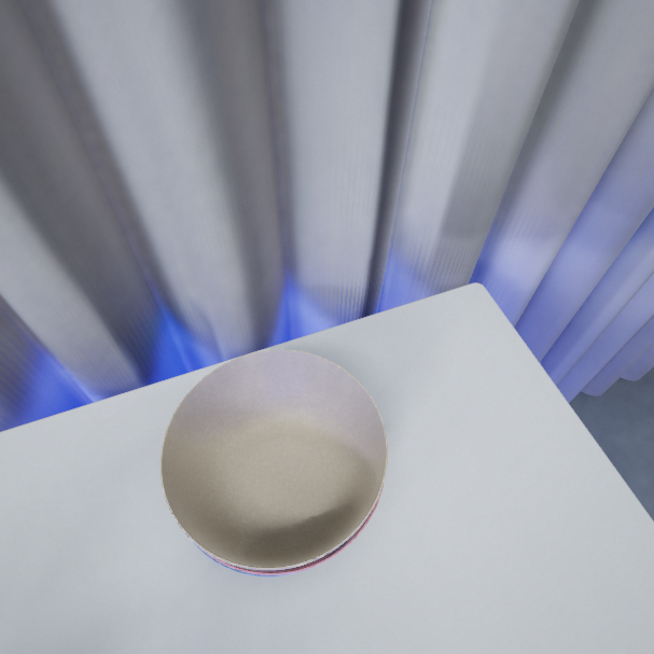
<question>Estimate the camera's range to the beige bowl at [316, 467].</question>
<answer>38.2 cm</answer>
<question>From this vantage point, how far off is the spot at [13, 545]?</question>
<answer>38.3 cm</answer>
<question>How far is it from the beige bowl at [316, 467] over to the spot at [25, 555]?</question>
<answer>23.3 cm</answer>
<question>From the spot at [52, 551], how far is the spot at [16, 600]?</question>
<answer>3.7 cm</answer>
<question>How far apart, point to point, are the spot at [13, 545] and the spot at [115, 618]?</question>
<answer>10.3 cm</answer>
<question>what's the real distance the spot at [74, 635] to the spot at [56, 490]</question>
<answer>11.0 cm</answer>
